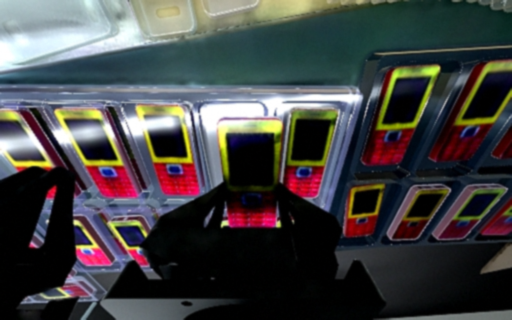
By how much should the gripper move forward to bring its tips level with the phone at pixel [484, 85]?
6.7 centimetres.

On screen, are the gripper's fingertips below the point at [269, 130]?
Yes.

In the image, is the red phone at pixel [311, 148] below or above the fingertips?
Above.

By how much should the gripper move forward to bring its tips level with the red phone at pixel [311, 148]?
4.4 centimetres.

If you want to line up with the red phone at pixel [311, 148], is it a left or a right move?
Right.

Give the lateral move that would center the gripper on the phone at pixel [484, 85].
26.1 centimetres to the right.

